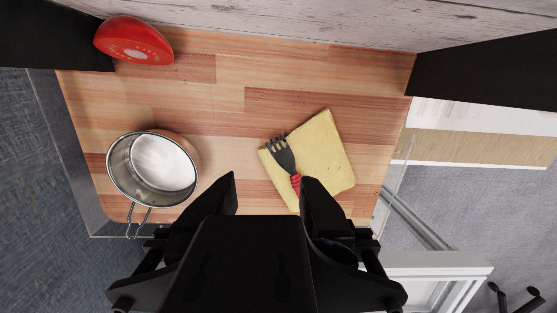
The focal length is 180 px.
Operator: How far is the point at x=33, y=131 from where the picture was taken in centimeters? A rough figure will do.
Robot: 23
Operator: Compute the norm of the vector from the silver pot at x=141, y=176 to the red toy food at x=116, y=36. (in centimeters) A rough figure will do.
Robot: 17
Operator: The silver pot at x=141, y=176 is how far from the camera in centimeters? A rough figure will do.
Robot: 24
Operator: What's the distance from my viewpoint to the yellow cloth at x=313, y=135 in centimeters? A rough figure will do.
Robot: 23
Operator: How far is the red toy food at x=116, y=36 from me, looking through this camera in centimeters? A rough figure will do.
Robot: 15
Operator: From where this photo was taken, how far away is the fork at x=286, y=164 in centimeters? A rough figure will do.
Robot: 24
Operator: Please determine how far apart the point at x=241, y=61 and the fork at x=286, y=164 are. (in centimeters) A rough figure will do.
Robot: 13
